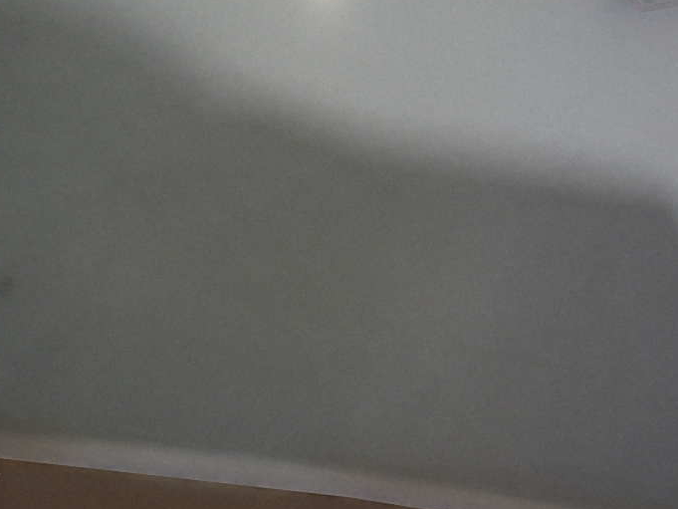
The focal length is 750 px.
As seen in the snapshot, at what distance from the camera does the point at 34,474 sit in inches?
3.73

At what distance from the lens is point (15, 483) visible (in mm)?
94

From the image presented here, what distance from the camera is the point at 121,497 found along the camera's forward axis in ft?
0.309

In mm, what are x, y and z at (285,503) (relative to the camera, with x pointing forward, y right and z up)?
(95, -7, -31)

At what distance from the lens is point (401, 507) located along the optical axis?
3.74 inches

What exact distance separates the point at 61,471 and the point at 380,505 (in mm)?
40

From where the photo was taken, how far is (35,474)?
9.5 centimetres

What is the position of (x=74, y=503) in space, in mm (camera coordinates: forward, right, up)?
(94, -33, -31)

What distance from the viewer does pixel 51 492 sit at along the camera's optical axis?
0.308ft

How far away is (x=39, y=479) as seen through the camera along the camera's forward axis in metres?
0.095

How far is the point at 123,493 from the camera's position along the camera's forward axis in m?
0.094

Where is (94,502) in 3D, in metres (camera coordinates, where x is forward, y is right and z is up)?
(0.094, -0.030, -0.031)

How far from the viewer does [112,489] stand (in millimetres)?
94
